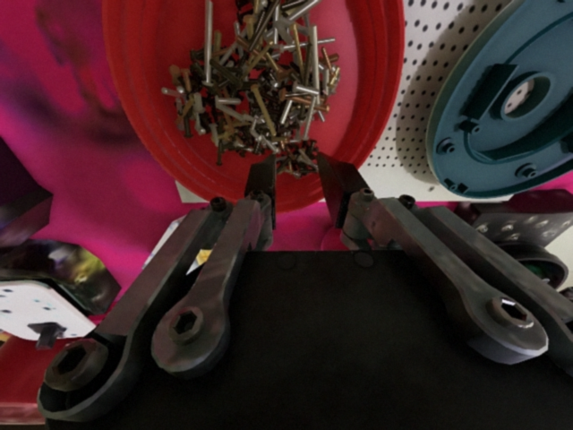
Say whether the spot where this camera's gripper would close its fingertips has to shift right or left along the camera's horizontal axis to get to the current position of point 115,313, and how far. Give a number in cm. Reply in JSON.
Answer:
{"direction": "left", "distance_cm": 3.5}

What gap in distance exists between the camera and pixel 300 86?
0.294 ft

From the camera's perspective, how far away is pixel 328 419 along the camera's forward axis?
0.088 feet

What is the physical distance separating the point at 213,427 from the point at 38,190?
0.803 feet

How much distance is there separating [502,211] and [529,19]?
0.14m

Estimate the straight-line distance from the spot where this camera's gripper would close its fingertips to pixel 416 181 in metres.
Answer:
0.10

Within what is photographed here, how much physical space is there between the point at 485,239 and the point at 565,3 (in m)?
0.12

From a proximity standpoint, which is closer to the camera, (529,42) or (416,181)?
(529,42)

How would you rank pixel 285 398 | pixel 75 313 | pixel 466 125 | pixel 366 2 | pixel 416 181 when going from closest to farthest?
1. pixel 285 398
2. pixel 366 2
3. pixel 466 125
4. pixel 416 181
5. pixel 75 313

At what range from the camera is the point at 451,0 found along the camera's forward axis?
3.60 inches

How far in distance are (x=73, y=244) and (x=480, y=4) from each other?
0.37m

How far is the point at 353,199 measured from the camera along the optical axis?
0.07m

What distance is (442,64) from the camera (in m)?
0.11

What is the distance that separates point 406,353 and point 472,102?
0.14 meters

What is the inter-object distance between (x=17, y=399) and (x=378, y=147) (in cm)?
44.9

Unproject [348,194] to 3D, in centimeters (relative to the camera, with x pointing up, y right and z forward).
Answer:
(0.8, 2.5, 7.7)

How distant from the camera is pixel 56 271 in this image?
0.623ft

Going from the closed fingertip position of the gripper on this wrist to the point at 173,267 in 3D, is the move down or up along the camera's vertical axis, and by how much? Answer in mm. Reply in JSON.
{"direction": "down", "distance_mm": 50}

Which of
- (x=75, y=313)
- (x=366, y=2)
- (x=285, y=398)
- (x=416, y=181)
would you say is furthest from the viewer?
(x=75, y=313)

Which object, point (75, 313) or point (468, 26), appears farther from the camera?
point (75, 313)

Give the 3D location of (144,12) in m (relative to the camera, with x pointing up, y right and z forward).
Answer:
(0.087, -0.061, 0.082)

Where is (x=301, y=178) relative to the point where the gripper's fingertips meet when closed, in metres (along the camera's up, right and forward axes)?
(-0.012, 0.005, 0.019)

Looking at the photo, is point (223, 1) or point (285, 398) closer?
point (285, 398)

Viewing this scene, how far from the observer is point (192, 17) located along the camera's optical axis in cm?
9.1

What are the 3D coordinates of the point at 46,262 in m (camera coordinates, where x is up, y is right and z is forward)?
(-0.047, -0.240, 0.190)

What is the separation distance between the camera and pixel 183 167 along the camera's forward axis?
0.397ft

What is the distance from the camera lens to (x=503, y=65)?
9.0cm
